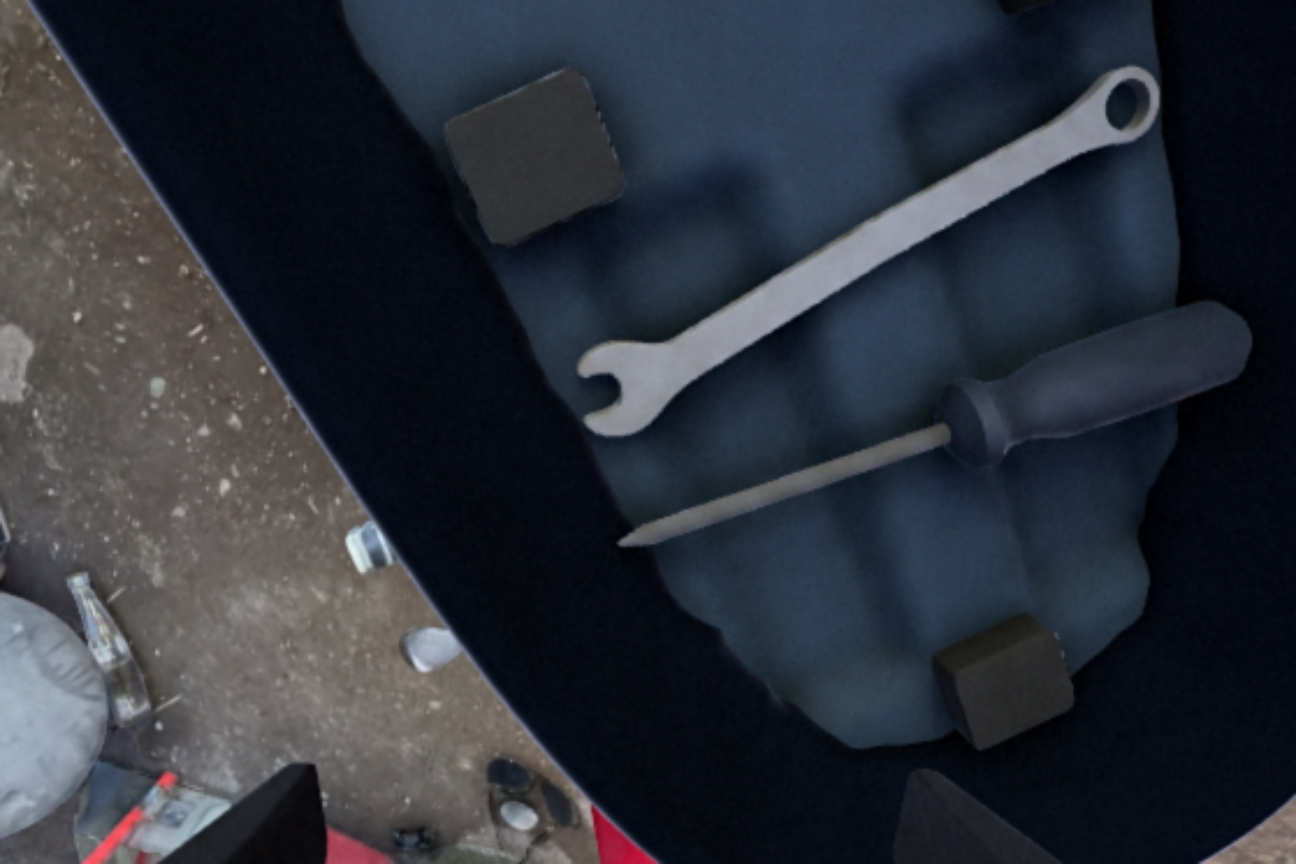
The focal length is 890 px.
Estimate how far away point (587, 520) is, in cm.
20.3
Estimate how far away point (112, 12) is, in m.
0.14
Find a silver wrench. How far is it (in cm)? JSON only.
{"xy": [678, 362], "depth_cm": 19.8}
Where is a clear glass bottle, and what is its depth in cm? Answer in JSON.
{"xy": [117, 661], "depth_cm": 125.1}
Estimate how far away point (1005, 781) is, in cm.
23.8
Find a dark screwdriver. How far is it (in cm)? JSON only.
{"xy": [1148, 353], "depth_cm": 19.7}
